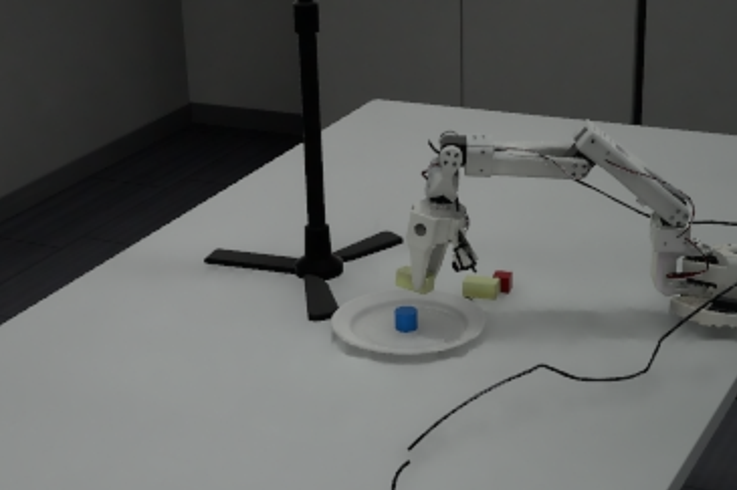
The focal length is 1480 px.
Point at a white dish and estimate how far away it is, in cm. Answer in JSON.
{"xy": [376, 317], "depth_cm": 168.9}
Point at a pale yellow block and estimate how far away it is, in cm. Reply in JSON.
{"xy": [491, 285], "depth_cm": 171.1}
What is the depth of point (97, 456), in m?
1.438
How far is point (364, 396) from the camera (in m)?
1.519
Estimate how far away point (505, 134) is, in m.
2.279
